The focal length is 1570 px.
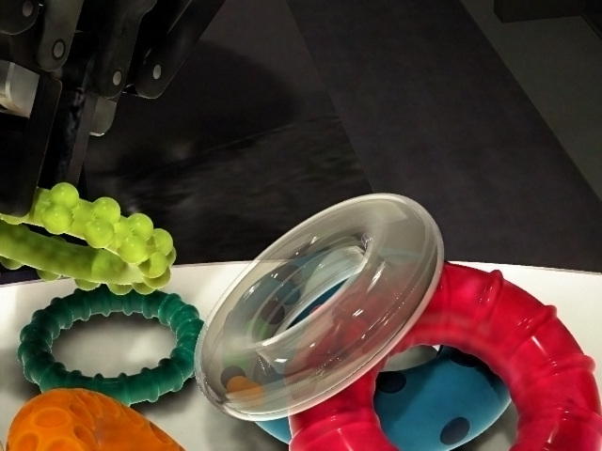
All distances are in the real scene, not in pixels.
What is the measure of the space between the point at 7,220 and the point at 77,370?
0.341 feet

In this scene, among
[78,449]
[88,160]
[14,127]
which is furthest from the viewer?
[88,160]

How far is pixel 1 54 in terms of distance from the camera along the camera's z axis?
398 mm

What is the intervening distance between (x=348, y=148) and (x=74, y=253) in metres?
0.410

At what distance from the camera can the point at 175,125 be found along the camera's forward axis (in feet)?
2.915

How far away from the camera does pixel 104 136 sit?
34.62 inches

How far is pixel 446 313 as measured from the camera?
1.518 ft

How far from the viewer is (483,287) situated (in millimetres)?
466

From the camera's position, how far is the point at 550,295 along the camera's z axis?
563 mm

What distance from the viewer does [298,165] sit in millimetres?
845

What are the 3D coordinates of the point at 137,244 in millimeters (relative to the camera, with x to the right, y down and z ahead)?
(-44, 5, 422)

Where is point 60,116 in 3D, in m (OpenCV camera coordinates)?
(-0.065, -0.030, 0.426)

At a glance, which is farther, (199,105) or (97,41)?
(199,105)

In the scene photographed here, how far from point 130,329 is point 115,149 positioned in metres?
0.333

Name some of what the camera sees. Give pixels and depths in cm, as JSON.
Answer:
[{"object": "clear ring", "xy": [365, 308], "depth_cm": 42.1}, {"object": "light green ring", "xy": [145, 272], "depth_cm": 43.3}]

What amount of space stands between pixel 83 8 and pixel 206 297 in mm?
159

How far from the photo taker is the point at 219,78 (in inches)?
36.94

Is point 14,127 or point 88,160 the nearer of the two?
point 14,127
